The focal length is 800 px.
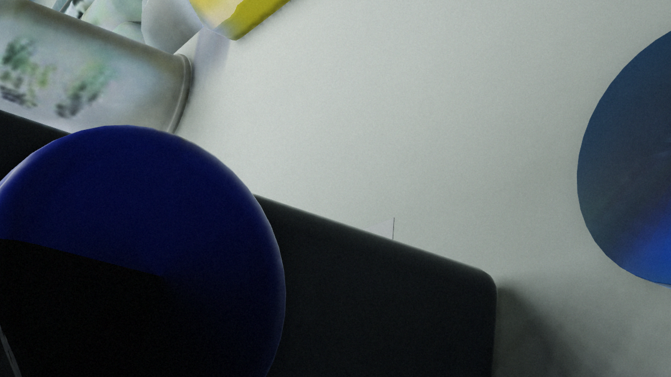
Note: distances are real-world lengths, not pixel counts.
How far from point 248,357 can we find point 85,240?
0.045 metres

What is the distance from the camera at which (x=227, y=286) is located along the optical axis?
0.595 feet

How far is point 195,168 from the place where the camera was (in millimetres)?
185

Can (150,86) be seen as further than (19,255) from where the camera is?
Yes

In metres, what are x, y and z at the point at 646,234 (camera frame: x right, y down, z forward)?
(0.082, 0.012, 0.214)

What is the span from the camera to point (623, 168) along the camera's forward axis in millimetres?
227

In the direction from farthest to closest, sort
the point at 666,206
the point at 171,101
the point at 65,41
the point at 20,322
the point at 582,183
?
the point at 171,101 > the point at 65,41 > the point at 582,183 > the point at 666,206 > the point at 20,322

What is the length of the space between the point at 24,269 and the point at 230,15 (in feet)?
1.385

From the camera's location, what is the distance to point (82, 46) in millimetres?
597

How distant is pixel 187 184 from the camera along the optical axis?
7.17 inches

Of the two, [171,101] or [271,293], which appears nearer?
[271,293]

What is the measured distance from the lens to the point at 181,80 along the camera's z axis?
637 mm

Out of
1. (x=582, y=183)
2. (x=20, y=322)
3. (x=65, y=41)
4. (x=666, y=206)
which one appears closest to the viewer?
(x=20, y=322)

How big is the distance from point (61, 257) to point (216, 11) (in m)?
0.422

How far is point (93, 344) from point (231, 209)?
0.148 ft

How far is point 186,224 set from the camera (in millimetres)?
179

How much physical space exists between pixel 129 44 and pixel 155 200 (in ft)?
1.580

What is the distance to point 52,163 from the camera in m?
0.167

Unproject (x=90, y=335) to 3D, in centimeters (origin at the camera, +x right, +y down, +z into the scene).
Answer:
(-4.9, 2.9, 16.0)

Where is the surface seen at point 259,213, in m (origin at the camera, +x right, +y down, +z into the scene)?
(-0.018, 0.006, 0.194)

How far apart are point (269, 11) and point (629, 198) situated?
368 mm

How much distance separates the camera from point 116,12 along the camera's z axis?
80.0 centimetres

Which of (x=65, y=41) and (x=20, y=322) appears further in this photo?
(x=65, y=41)
